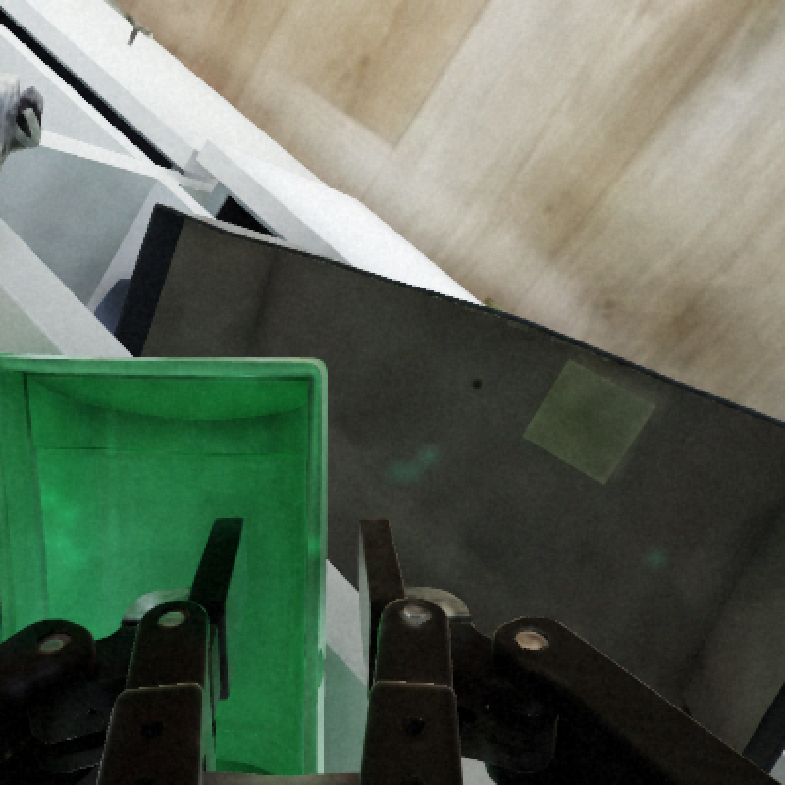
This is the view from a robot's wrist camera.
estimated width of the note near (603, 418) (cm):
4.6
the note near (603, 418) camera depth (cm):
33.6
